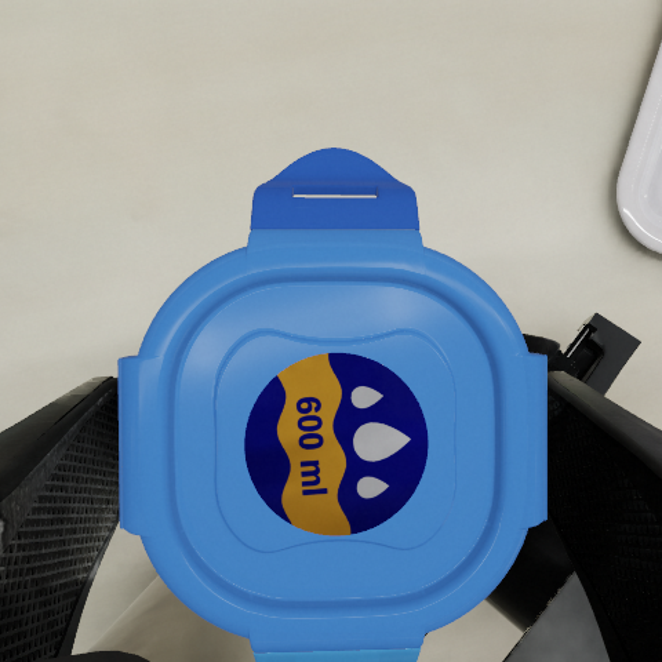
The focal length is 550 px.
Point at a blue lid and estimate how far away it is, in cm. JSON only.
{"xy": [371, 501], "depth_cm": 10.9}
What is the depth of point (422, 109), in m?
0.281
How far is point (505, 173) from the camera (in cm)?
28.4
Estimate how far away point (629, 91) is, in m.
0.287
